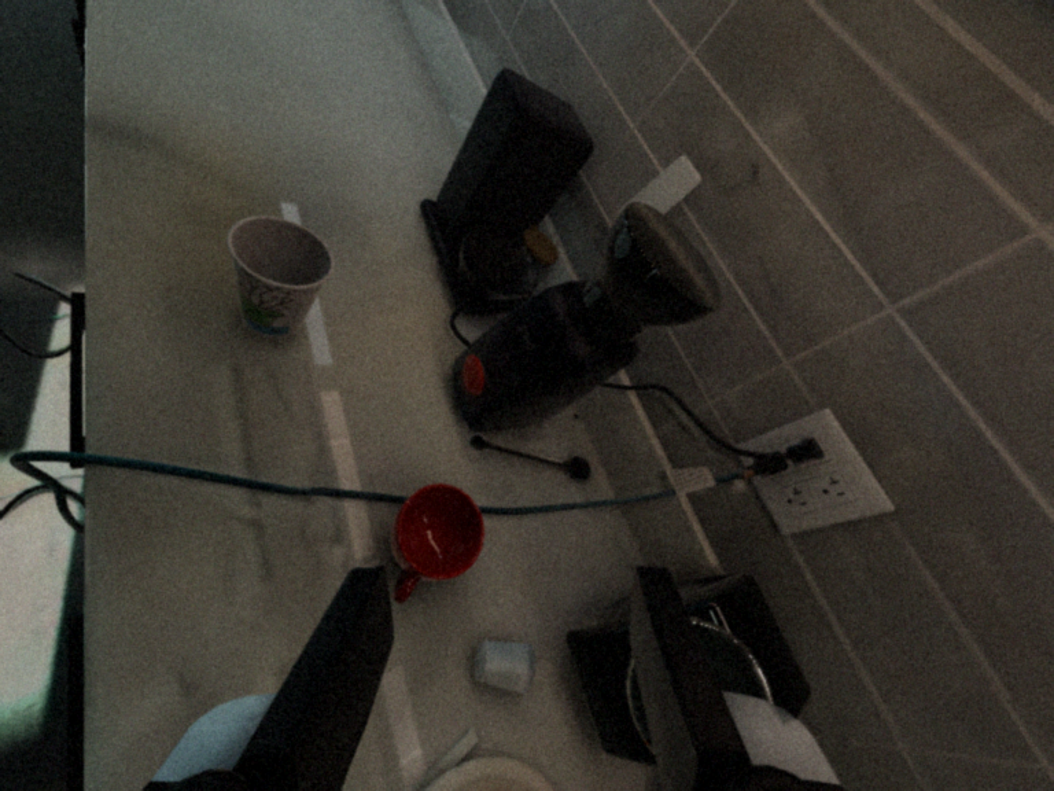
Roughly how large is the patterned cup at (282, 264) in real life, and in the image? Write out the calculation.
Physical size ≈ 12.3 cm
Opposite edges: (273, 217), (296, 333)
Size in pixels = √((296 - 273)² + (333 - 217)²) = 118 px
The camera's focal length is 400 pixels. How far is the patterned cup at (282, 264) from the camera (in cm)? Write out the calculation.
Distance = focal length · physical size / size in pixels = 400 · 12.3 / 118 = 41.7 cm
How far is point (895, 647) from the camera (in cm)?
41.0
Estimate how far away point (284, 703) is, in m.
0.058
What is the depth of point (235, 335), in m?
0.436
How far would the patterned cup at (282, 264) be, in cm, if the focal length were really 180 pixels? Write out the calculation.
Distance = focal length · physical size / size in pixels = 180 · 12.3 / 118 = 18.8 cm
